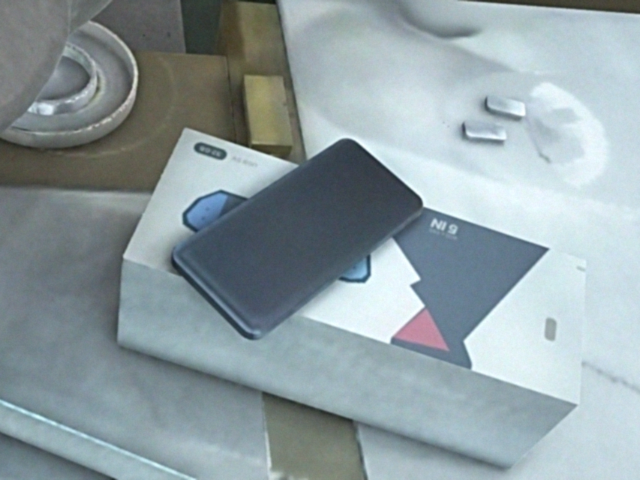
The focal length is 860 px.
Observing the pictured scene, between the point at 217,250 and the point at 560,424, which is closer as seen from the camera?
the point at 217,250

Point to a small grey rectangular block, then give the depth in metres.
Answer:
[485,129], 0.734 metres

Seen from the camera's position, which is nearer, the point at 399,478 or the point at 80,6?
the point at 80,6

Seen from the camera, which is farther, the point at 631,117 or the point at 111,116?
the point at 631,117

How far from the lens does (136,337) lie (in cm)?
53.4

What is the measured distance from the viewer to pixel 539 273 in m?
0.529

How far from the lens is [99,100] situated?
0.666m

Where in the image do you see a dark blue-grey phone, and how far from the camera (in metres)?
(250,286), 0.467 metres

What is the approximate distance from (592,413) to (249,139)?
0.327 metres

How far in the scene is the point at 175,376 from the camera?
1.787 feet

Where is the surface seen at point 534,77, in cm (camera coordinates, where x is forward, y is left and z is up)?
(79.9, -20.1, 15.2)

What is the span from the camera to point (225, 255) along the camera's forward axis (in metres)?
0.475

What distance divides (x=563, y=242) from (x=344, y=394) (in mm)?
256

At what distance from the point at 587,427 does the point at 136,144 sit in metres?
0.388

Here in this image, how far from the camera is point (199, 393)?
0.542m

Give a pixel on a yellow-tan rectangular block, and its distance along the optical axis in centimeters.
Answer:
[262,103], 69.2 centimeters

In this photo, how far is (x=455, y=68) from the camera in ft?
2.564

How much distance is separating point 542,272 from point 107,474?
0.942 feet

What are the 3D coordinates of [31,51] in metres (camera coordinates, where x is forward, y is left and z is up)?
(0.297, 0.100, 0.065)

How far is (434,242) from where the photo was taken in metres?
0.524
